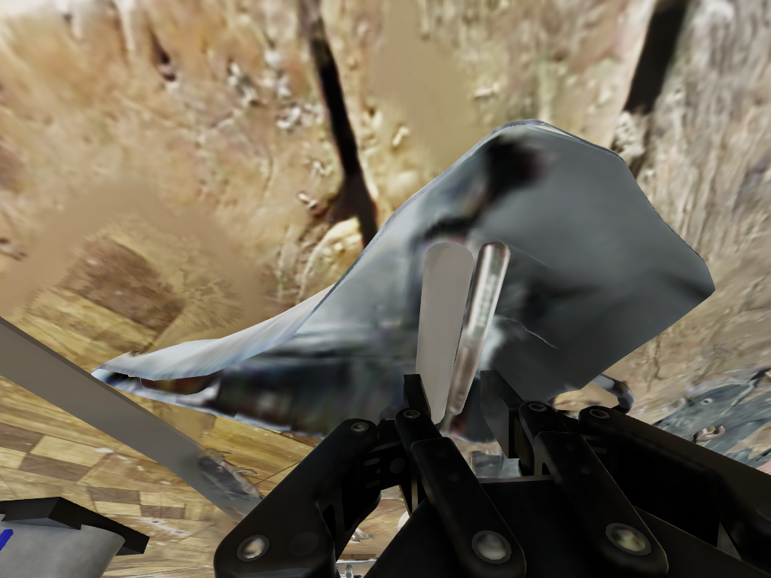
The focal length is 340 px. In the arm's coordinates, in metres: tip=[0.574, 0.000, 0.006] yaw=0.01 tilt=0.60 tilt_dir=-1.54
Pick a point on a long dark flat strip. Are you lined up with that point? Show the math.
Long dark flat strip: at (30, 353)
Going straight down, the gripper lands at: (446, 375)
Error right in the image ≈ -0.225 m
Error up in the image ≈ 0.002 m
Image right, in the arm's axes = (cos(yaw), sin(yaw)) = (cos(0.01), sin(0.01)) = (1.000, 0.010)
Image up, in the arm's axes = (-sin(yaw), cos(yaw)) = (-0.010, 1.000)
Move = error right × image right + error up × image up = -0.225 × (1.000, 0.010) + 0.002 × (-0.010, 1.000) = (-0.225, 0.000) m
Goal = tip + move = (0.574, 0.000) + (-0.225, 0.000) = (0.349, 0.000) m
Length of the move = √((-0.225)² + 0.000²) = 0.225 m
Lined up (within 0.02 m)? 0.225 ≥ 0.02, so no
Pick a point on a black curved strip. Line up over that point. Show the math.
Black curved strip: at (625, 391)
Going straight down, the gripper lands at: (446, 375)
Error right in the image ≈ 0.139 m
Error up in the image ≈ -0.069 m
Image right, in the arm's axes = (cos(yaw), sin(yaw)) = (cos(0.01), sin(0.01)) = (1.000, 0.010)
Image up, in the arm's axes = (-sin(yaw), cos(yaw)) = (-0.010, 1.000)
Move = error right × image right + error up × image up = 0.139 × (1.000, 0.010) + (-0.069) × (-0.010, 1.000) = (0.140, -0.068) m
Goal = tip + move = (0.574, 0.000) + (0.140, -0.068) = (0.714, -0.068) m
Length of the move = √(0.140² + (-0.068)²) = 0.156 m
Lined up before moving (within 0.02 m)? 0.156 ≥ 0.02, so no
